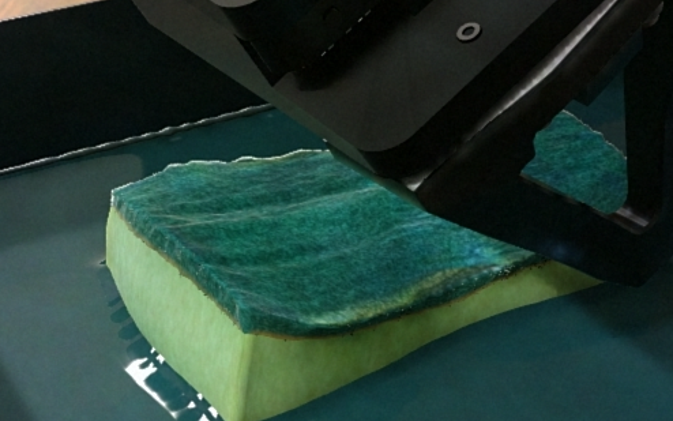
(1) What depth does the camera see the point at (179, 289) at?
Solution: approximately 11 inches
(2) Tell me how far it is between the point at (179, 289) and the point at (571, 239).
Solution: approximately 3 inches
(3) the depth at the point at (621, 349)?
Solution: approximately 12 inches
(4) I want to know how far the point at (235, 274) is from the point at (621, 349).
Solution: approximately 3 inches
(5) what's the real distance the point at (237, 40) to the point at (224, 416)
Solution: approximately 3 inches
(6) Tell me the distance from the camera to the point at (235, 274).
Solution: approximately 11 inches
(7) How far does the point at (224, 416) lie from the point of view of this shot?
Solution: approximately 11 inches
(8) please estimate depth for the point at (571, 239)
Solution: approximately 10 inches
